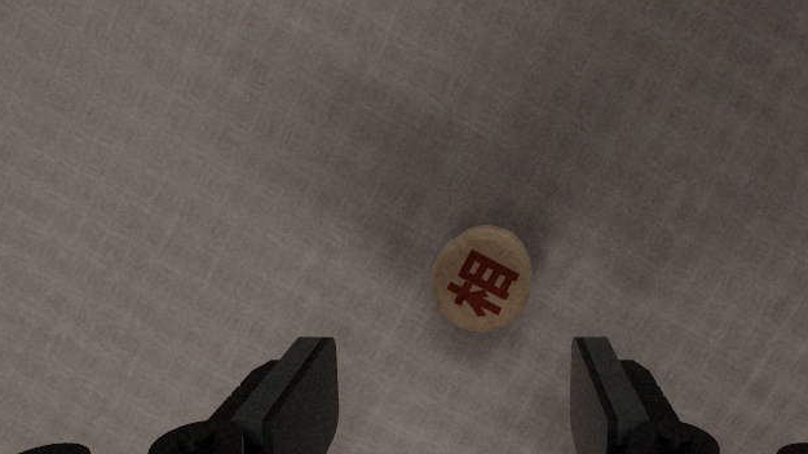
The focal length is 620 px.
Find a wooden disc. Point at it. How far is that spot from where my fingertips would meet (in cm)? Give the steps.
Where the fingertips would meet: at (452, 387), depth ≈ 12.9 cm
Wooden disc: at (468, 269), depth ≈ 14.5 cm
Ahead = object depth − fingertip depth = 14.5 − 12.9 = 1.6 cm
Right of the fingertips ≈ 0.3 cm
Down from the fingertips ≈ -2.3 cm
Straight-line distance = √(ahead² + right² + down²) = √(1.6² + 0.3² + (-2.3)²) = 2.8 cm
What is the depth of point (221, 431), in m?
0.089
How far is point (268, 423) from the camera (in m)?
0.094
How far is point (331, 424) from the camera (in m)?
0.128
